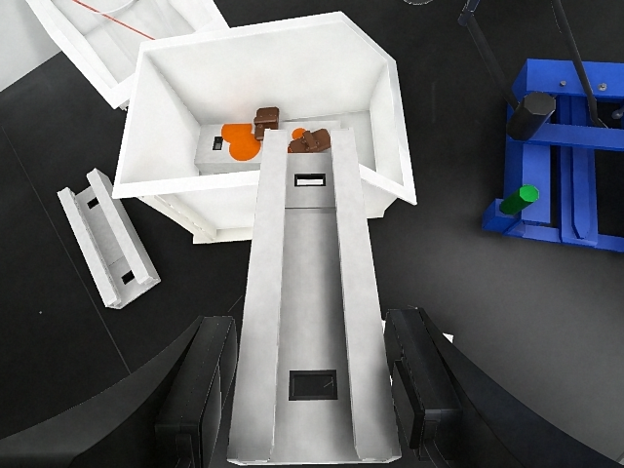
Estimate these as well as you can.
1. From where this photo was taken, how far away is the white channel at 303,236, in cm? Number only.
15.9
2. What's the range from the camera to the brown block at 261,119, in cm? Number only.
34.0
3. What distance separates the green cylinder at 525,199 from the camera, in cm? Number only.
24.4
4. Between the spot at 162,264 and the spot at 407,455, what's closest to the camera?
spot at 407,455
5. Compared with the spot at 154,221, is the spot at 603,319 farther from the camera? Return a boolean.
false
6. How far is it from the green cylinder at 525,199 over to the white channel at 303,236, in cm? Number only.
18.2
